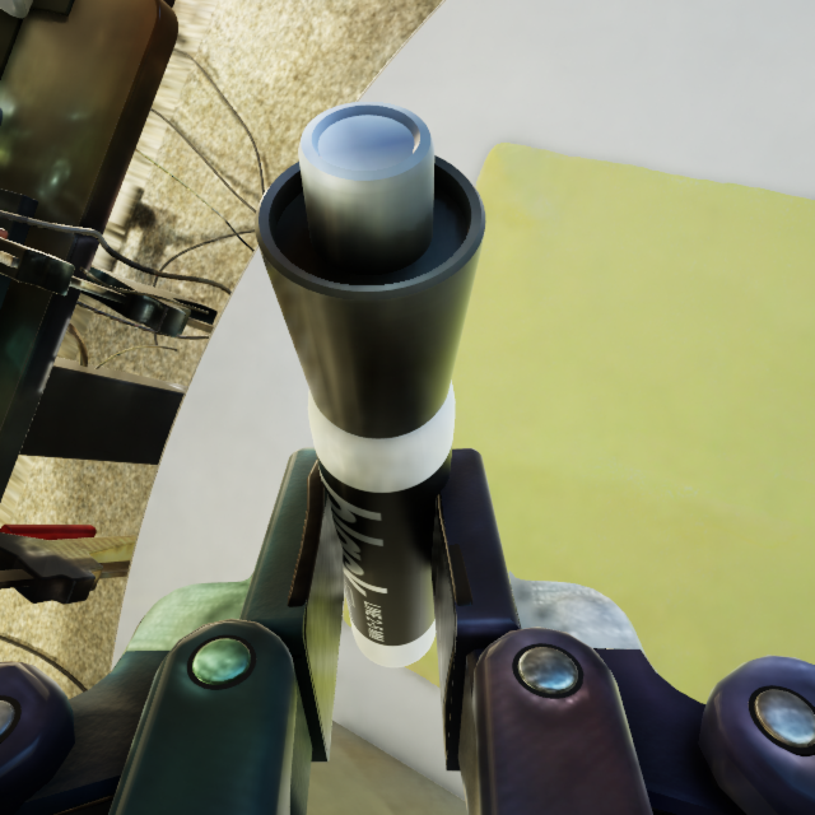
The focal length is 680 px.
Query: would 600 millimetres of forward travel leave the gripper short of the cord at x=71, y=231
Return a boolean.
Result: False
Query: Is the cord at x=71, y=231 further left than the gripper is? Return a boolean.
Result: True
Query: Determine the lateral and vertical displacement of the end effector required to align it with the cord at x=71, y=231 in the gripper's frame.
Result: Left 217 millimetres, down 38 millimetres
